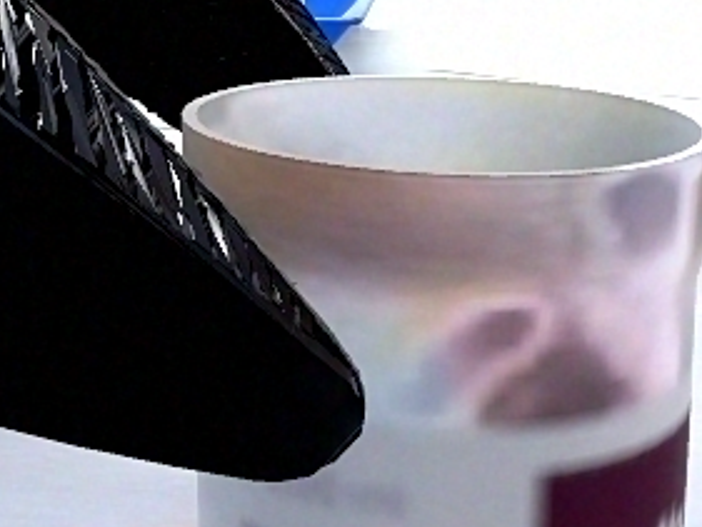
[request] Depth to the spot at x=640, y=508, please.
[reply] around 17.3 centimetres
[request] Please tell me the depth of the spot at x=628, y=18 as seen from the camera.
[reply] around 99.8 centimetres
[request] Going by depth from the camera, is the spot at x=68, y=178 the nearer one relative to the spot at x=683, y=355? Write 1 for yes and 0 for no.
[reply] 1
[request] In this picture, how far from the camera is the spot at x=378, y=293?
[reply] around 15.8 centimetres
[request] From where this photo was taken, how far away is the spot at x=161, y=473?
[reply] around 30.5 centimetres
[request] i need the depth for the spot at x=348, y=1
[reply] around 93.3 centimetres
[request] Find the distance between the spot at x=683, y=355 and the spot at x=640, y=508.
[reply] around 1.8 centimetres
